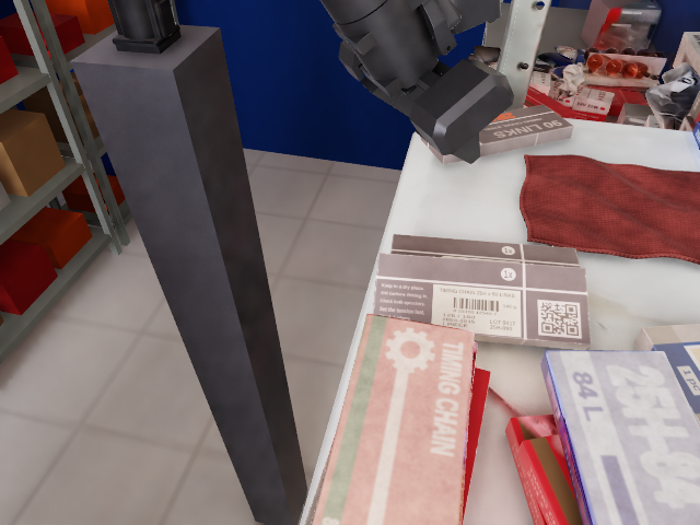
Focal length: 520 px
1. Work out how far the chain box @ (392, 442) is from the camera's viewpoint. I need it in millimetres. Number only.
221
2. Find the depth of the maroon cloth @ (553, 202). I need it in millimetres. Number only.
412
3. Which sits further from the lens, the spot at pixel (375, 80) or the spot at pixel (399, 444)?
spot at pixel (375, 80)
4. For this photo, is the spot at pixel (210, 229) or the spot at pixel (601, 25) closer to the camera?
spot at pixel (210, 229)
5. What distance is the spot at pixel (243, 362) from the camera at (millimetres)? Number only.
1045
